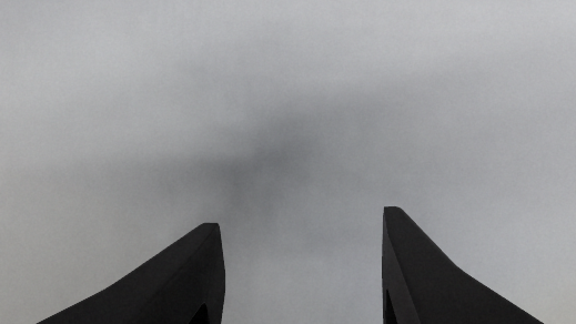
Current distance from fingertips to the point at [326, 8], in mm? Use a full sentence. The distance from the fingertips to the point at [326, 8] is 50 mm.
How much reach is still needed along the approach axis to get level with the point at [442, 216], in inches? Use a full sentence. The fingertips would draw even with the point at [442, 216] after a forward move of 2.0 in.
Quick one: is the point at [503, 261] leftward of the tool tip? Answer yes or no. No
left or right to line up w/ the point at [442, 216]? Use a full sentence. With the gripper as reference, the point at [442, 216] sits to the right.
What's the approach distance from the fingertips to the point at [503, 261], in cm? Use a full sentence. Along the tool axis, the point at [503, 261] sits beyond the tool tip by 5.1 cm.
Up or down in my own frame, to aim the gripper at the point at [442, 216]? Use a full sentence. To aim directly at the point at [442, 216], the end effector must shift, in its own frame, down.
